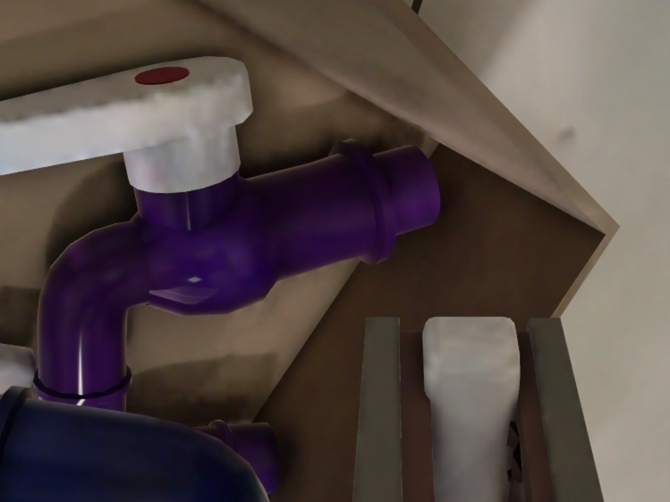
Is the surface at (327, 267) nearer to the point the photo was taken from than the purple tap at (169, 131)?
no
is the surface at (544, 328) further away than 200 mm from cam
no
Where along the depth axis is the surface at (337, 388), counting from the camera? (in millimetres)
It's about 224 mm away.
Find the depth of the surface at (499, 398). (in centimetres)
Roughly 9.6 cm.
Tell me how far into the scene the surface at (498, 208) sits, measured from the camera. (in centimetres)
Its depth is about 20.7 cm.
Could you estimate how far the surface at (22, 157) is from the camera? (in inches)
6.6 in, roughly.
